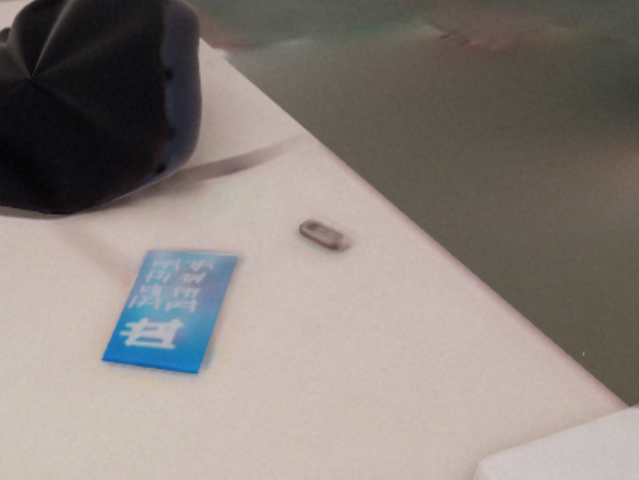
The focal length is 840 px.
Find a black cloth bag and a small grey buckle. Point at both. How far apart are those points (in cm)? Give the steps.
Black cloth bag: pixel (50, 83), depth ≈ 86.3 cm
Small grey buckle: pixel (340, 245), depth ≈ 77.6 cm
Gap across the image ≈ 32.9 cm
Depth gap = 86.3 − 77.6 = 8.7 cm
Total distance = √(gap across the image² + depth gap²) = √(32.9² + 8.7²) = 34.0 cm
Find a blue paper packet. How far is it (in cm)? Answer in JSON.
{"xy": [155, 313], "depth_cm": 70.3}
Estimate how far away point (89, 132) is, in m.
0.836
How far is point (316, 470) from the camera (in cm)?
58.9
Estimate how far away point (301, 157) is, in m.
0.905
